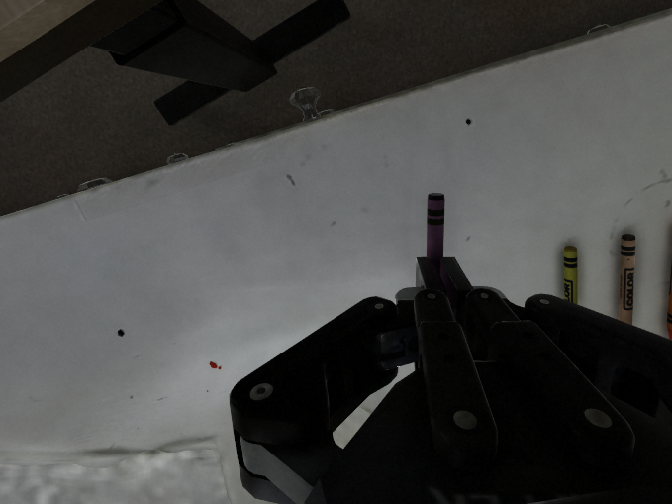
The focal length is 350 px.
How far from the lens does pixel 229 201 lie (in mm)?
226

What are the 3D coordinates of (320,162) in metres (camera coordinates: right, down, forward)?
(-0.008, -0.056, 0.213)

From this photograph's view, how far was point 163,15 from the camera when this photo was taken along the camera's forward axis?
38.2cm

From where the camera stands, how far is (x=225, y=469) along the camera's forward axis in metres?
0.309

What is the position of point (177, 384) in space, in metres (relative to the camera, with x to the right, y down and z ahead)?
(-0.112, 0.093, 0.281)

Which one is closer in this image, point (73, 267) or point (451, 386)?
point (451, 386)

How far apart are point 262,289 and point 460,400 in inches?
7.42

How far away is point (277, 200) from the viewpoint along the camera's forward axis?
224 millimetres

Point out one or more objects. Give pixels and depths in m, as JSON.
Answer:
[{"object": "purple crayon", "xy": [432, 213], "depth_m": 0.153}, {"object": "brown crayon", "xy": [630, 249], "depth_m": 0.212}]

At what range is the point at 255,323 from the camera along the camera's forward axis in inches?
10.15

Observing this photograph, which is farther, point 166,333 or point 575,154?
point 166,333

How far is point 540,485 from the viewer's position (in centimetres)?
6.4

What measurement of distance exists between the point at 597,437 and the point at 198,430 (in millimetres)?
292

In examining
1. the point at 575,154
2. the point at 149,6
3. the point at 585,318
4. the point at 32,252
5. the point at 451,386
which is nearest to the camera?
the point at 451,386

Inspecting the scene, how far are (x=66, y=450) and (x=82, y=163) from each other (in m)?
1.060

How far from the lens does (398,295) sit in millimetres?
137

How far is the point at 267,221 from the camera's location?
0.753ft

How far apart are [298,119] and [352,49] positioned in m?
0.250
